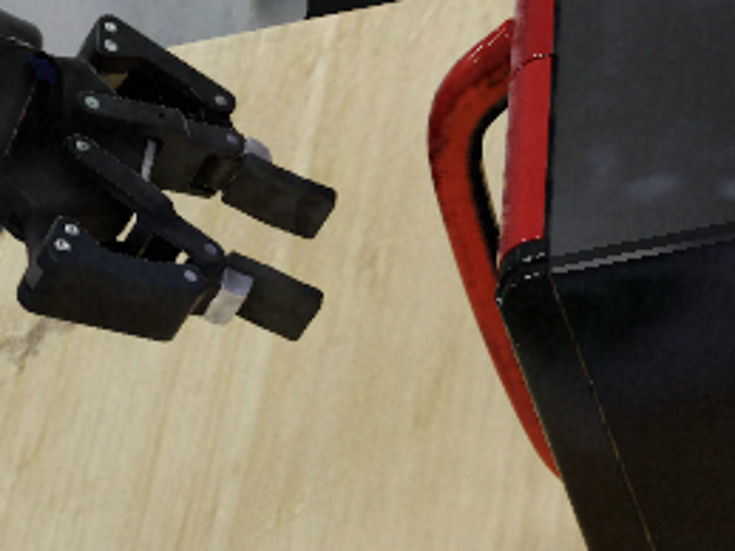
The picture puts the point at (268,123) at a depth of 1.8 m.
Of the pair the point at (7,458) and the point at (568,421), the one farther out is the point at (7,458).
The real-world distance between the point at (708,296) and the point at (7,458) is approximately 0.6 m.
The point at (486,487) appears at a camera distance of 1.5 m.
